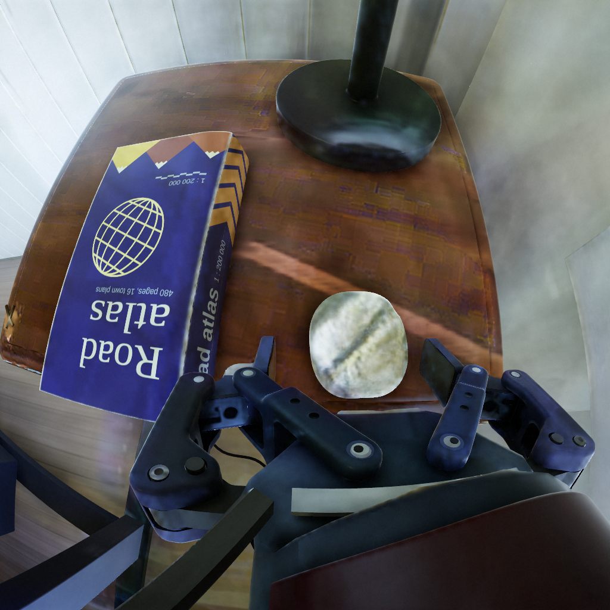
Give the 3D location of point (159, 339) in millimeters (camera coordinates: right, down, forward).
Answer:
(-75, 18, 146)

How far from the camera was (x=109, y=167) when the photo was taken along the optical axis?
188 mm

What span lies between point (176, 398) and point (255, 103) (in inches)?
10.64

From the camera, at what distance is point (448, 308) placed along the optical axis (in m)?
0.190

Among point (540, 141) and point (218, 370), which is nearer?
point (218, 370)

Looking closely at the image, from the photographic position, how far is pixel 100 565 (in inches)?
12.00

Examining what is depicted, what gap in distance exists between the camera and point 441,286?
19.4 centimetres

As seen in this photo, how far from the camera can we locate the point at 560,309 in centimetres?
22.2

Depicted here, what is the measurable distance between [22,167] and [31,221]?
25.7 centimetres

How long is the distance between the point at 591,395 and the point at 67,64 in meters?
0.712

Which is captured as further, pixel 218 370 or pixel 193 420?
pixel 218 370

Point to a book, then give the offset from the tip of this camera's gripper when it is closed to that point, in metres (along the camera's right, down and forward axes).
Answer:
[160,205], offset (-0.116, -0.086, 0.002)

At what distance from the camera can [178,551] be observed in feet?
1.751

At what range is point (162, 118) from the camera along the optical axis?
9.49 inches

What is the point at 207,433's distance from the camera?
10.8cm

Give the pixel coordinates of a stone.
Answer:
(365, 352)

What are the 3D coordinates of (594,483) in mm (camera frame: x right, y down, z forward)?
(225, 139, 131)

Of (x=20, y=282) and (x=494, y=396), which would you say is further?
(x=20, y=282)

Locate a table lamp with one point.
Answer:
[312, 104]

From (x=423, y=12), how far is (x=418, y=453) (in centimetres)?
44.0
